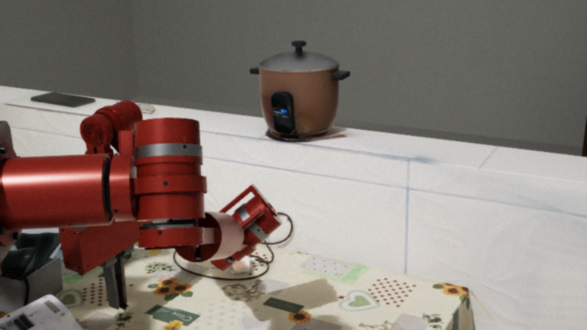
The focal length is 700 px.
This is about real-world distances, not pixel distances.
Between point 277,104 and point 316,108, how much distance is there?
8.1 cm

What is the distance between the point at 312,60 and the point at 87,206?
2.441 feet

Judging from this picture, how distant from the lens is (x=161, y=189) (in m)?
0.763

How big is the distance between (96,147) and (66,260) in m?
0.183

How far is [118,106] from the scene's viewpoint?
111.4 cm

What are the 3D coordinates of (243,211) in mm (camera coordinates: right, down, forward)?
(-78, 73, 1089)

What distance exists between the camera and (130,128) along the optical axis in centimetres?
112.0

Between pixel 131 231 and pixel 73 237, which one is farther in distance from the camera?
pixel 131 231

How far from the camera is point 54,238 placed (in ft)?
4.307

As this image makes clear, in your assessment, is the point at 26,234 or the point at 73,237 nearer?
the point at 73,237

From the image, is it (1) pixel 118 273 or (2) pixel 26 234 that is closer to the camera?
(1) pixel 118 273

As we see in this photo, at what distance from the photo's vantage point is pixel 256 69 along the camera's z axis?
1.481m

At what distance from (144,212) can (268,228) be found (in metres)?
0.345

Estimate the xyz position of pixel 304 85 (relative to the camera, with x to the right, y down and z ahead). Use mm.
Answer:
(22, -157, 1393)

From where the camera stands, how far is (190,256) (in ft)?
2.938

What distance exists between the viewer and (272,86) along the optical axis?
141.4cm

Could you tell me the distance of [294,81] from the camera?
1.391 metres
